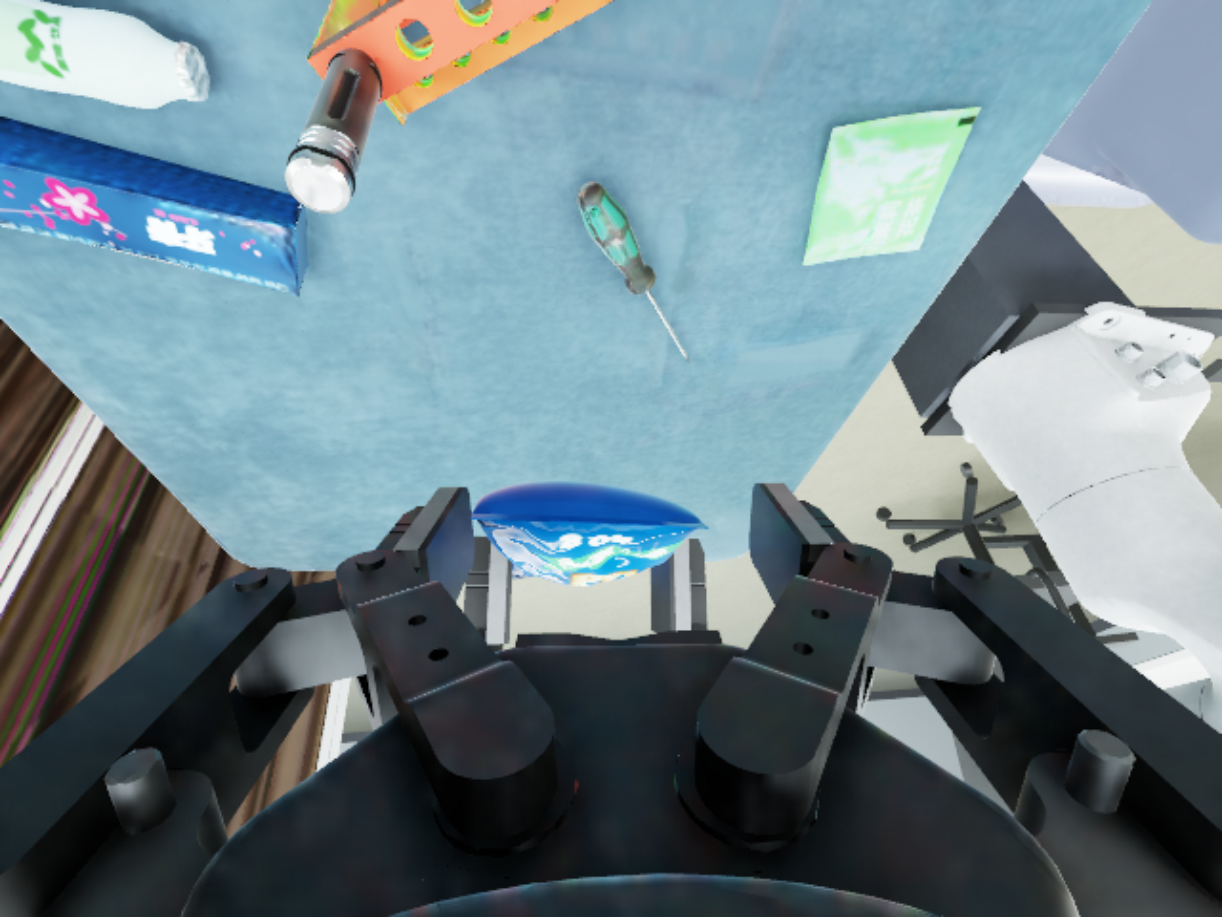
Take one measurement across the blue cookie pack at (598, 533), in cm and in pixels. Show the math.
Real size ≈ 5.0 cm
Endpoints: (484, 533), (690, 533)
Apparent size = 690 - 484 = 206 px
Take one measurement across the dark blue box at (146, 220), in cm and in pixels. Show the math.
Real size ≈ 5.6 cm
Endpoints: (137, 255), (163, 160)
Apparent size = √((163 - 137)² + (255 - 160)²) = 98 px
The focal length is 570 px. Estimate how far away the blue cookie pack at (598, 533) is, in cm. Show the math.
Depth = focal length · real size / apparent size = 570 · 5.0 / 206 = 13.8 cm
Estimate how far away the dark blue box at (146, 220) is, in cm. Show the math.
Depth = focal length · real size / apparent size = 570 · 5.6 / 98 = 32.6 cm
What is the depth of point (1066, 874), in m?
0.06
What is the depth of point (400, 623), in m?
0.08
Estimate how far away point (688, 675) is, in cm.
7.8
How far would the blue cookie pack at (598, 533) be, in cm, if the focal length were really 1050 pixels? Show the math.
Depth = focal length · real size / apparent size = 1050 · 5.0 / 206 = 25.5 cm
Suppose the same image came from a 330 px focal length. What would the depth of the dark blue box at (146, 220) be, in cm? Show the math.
Depth = focal length · real size / apparent size = 330 · 5.6 / 98 = 18.9 cm
